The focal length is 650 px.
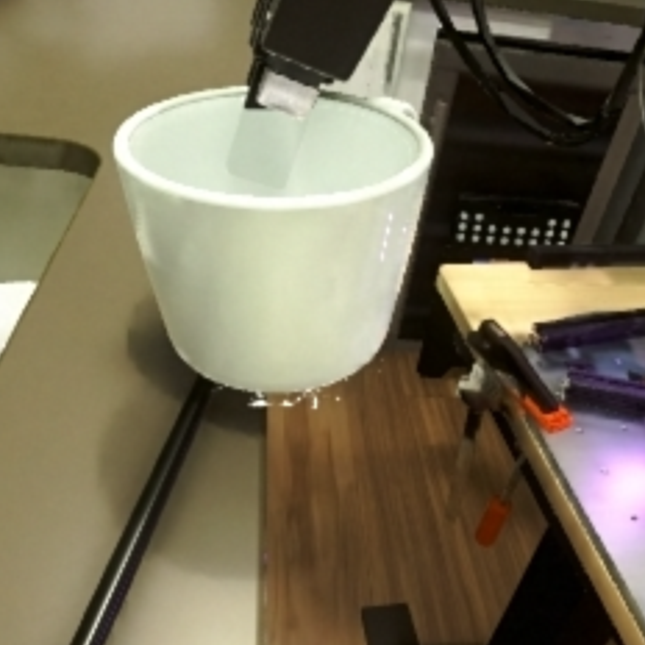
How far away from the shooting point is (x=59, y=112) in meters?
0.423

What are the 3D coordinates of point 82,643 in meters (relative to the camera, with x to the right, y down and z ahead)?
(-0.054, 0.073, 0.149)

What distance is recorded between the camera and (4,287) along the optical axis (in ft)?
1.162

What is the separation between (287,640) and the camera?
109.0cm

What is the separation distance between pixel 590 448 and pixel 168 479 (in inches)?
15.12

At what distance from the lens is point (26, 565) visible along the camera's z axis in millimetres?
171

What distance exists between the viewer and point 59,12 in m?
0.624

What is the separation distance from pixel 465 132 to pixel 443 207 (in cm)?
18.3

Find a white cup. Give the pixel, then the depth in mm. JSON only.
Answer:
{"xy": [271, 304], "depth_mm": 169}

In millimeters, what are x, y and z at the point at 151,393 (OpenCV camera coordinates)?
(-59, 25, 227)

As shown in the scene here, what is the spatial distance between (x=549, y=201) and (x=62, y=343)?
143.0 centimetres

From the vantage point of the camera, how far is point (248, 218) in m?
0.152

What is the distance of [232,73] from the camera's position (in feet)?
1.767

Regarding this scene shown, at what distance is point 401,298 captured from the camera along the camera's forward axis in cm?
160.1
